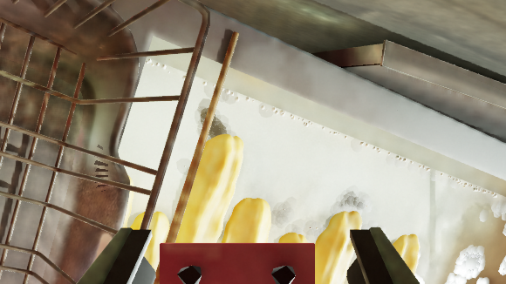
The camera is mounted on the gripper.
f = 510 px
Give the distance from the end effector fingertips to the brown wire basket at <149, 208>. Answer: 0.092 meters
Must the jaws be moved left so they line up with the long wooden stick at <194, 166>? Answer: Yes
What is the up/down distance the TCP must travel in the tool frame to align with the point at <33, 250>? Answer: 0.085 meters down
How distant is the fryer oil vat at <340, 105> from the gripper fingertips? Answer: 0.311 meters
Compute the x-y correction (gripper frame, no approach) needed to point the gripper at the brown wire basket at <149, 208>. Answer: 0.058 meters left and 0.017 meters down
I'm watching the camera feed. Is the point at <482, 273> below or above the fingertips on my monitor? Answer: Below
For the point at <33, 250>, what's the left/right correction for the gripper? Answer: 0.167 meters left
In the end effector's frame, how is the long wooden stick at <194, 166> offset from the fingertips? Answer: 0.054 meters left, 0.046 meters down and 0.226 meters forward
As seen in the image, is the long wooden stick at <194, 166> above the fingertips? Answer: Yes
